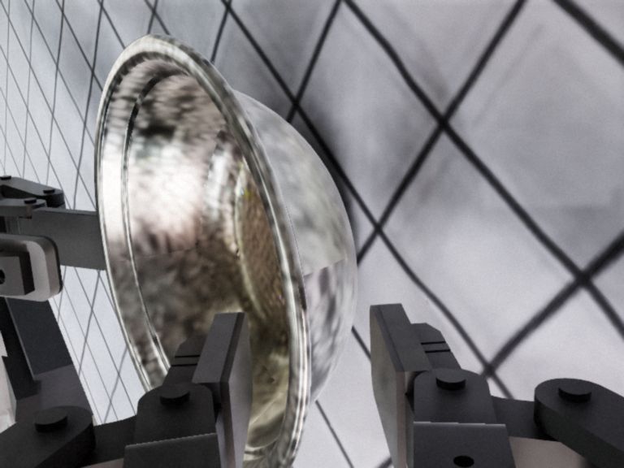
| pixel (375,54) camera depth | 17.6 cm. |
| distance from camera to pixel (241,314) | 15.3 cm. |
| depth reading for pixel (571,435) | 10.2 cm. |
